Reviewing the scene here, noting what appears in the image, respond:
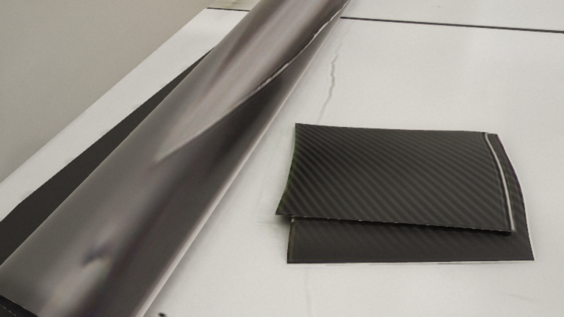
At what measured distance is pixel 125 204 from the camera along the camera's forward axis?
0.194 meters

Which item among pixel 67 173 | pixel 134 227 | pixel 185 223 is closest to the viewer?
pixel 134 227

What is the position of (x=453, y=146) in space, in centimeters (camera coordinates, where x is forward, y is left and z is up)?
(26.5, -11.2, 0.8)

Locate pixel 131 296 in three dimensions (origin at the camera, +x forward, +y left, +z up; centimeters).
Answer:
(18.5, 6.8, -6.2)

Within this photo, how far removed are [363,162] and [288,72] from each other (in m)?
0.089

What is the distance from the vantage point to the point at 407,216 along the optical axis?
0.229 meters

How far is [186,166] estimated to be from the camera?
0.218 metres

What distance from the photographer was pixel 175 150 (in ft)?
0.718

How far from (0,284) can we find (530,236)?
0.252 metres

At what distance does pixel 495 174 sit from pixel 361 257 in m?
0.094

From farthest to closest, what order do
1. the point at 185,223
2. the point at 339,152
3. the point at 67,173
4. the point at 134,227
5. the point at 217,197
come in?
the point at 67,173
the point at 339,152
the point at 217,197
the point at 185,223
the point at 134,227

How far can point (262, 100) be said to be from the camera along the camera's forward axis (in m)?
0.271

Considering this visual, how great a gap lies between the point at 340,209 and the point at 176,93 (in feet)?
0.400

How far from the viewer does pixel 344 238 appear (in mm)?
232

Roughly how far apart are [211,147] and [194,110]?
25mm

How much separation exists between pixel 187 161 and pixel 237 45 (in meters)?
0.104

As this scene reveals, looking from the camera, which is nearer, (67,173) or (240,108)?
(240,108)

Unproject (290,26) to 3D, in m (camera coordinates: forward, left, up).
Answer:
(0.310, -0.006, 0.100)

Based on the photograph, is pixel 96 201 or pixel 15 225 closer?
pixel 96 201

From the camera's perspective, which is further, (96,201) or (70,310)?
(96,201)

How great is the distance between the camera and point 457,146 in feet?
0.869

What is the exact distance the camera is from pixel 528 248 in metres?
0.214

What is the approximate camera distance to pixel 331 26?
0.368 meters
